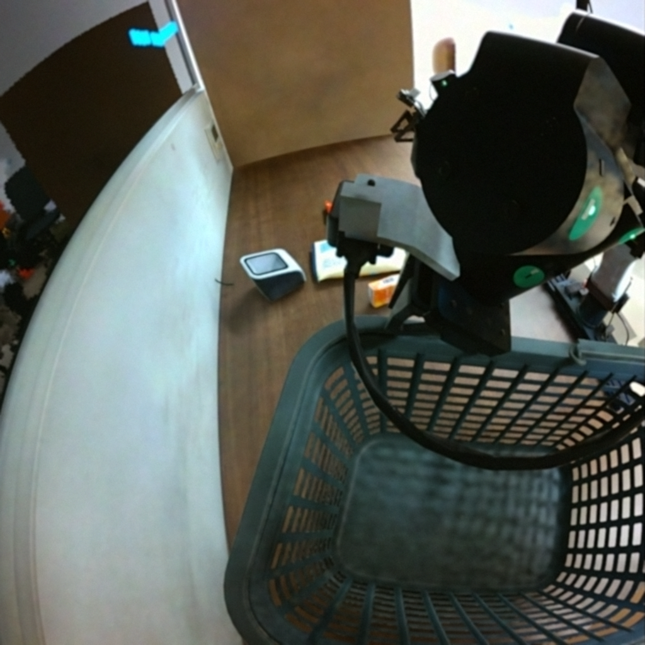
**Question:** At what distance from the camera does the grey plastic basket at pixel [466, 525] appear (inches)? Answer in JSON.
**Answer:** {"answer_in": 14.0}

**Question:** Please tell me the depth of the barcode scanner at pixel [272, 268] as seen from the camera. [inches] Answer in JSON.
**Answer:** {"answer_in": 27.2}

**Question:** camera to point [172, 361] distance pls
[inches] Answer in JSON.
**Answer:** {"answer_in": 17.2}

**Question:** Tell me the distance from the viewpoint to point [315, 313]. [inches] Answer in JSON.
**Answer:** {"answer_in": 25.8}

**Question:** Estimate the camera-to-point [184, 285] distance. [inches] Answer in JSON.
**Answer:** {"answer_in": 21.4}

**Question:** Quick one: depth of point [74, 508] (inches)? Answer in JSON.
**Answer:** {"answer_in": 6.9}

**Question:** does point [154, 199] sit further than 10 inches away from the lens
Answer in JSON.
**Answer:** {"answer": true}

